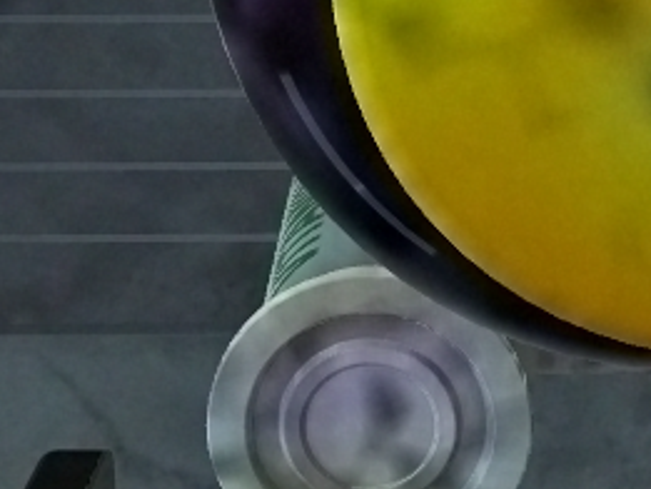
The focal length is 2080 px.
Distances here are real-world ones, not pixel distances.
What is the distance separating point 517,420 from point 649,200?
8.7cm

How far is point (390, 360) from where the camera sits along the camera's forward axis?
0.222 metres

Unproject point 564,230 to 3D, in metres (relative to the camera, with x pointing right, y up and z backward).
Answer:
(0.016, 0.001, -0.139)

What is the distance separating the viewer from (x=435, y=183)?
139mm

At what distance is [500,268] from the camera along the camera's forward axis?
14.0 cm

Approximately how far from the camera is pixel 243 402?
224 millimetres

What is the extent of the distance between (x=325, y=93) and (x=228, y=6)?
1.1cm

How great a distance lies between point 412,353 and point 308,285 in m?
0.013

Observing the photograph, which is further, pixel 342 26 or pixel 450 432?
pixel 450 432

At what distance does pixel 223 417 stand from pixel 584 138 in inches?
3.74

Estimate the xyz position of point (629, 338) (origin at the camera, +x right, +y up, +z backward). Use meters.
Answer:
(0.021, -0.006, -0.142)

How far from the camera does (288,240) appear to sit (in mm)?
261

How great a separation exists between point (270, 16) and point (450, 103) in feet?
0.083

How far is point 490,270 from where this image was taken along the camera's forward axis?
0.141m

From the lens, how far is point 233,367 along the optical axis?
0.222 meters

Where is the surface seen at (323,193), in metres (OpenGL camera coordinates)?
(0.000, 0.004, -0.165)

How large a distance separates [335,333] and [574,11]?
3.64 inches

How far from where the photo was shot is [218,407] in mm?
224

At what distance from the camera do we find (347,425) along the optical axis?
0.225 metres
